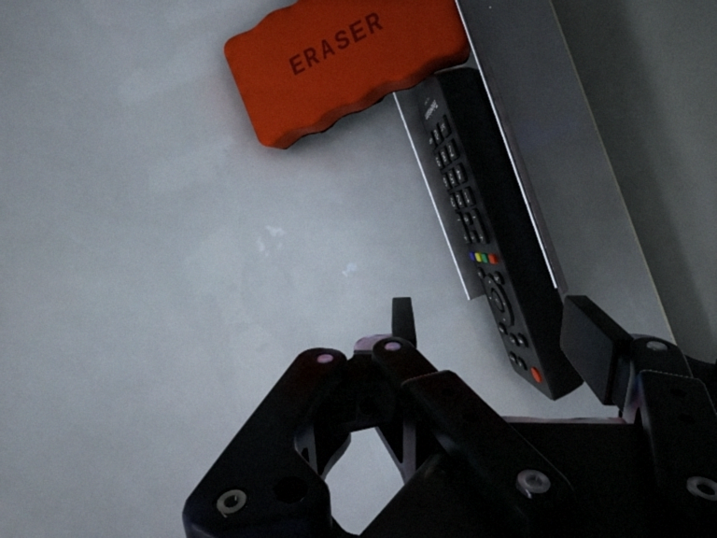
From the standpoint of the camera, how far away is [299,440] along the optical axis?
9.3 centimetres

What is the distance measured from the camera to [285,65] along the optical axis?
21.2cm

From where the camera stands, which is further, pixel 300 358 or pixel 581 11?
pixel 581 11

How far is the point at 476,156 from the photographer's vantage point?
194 millimetres

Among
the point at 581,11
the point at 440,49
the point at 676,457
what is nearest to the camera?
the point at 676,457

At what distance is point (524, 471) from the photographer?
0.071m

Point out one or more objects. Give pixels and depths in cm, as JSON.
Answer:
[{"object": "metal marker tray", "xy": [480, 59], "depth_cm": 18.5}]

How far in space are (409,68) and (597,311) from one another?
12.9 centimetres

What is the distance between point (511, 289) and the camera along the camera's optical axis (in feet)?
0.659

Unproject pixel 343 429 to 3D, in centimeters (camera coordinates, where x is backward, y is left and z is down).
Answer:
(-12.0, 0.4, 4.3)

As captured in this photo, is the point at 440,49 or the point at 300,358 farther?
the point at 440,49

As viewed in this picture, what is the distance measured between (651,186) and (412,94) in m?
0.167

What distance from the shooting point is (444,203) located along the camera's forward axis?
24.5 cm

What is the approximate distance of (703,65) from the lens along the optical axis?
27.7cm

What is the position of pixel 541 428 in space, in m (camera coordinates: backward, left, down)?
(-0.092, -0.038, 0.033)

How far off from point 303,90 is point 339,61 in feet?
0.070

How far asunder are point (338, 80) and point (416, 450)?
169mm

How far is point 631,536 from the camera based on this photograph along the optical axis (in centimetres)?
6.8
